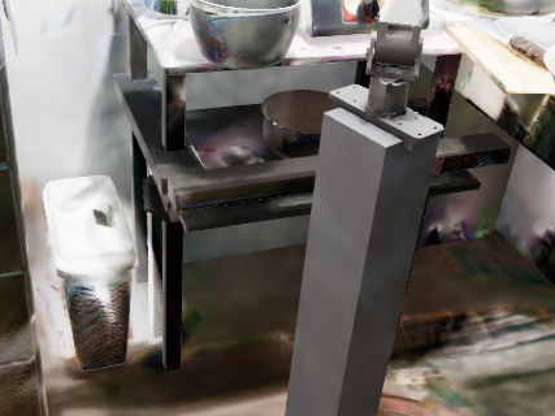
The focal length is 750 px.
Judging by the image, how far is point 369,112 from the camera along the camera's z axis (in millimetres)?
1221

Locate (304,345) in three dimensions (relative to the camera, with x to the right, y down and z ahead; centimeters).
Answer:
(5.5, 27.6, 151.1)

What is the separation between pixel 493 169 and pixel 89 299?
1288mm

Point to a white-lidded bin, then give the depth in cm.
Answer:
[81,208], 175.2 cm

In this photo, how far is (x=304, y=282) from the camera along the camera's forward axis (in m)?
1.444

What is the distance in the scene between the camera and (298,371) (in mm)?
1560

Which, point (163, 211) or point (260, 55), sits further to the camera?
point (163, 211)

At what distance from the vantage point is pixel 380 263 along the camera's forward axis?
1.328 m

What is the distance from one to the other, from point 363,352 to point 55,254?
0.701 m

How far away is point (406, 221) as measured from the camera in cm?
132.0

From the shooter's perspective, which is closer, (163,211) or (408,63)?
(408,63)

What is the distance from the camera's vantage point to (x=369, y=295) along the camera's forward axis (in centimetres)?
135.9

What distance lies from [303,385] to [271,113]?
65.3 cm

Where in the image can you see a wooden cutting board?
(486, 53)

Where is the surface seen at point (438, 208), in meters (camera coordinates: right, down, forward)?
(0.493, 0.002, 2.309)

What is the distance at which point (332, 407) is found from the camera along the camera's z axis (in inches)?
59.31

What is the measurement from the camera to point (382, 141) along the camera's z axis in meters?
1.186

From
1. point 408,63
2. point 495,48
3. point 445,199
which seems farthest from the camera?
point 445,199

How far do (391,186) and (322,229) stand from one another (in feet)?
0.571
